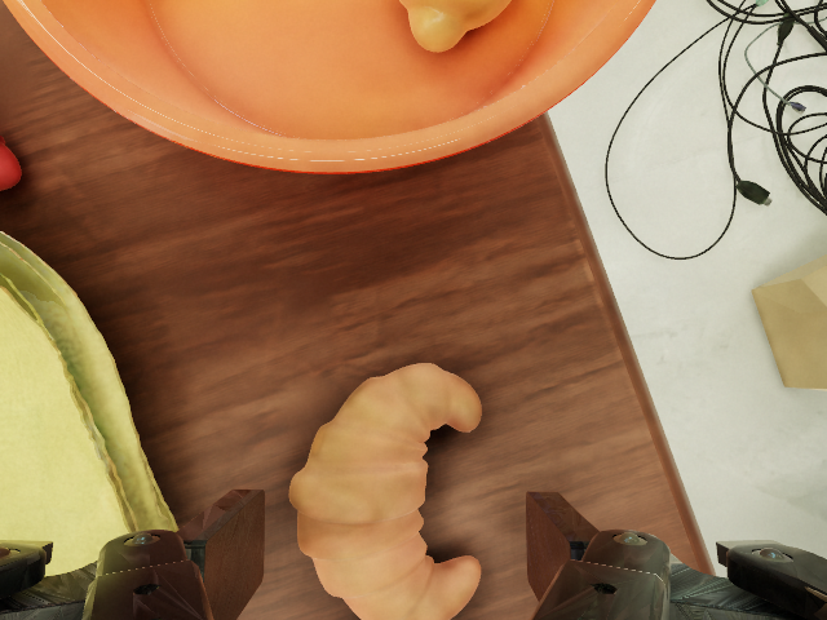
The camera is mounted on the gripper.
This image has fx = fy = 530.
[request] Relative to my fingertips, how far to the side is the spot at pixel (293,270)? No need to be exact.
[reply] 3 cm to the left
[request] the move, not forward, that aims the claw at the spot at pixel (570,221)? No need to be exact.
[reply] 5 cm to the right / 8 cm up
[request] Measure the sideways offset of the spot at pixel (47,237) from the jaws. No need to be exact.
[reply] 10 cm to the left
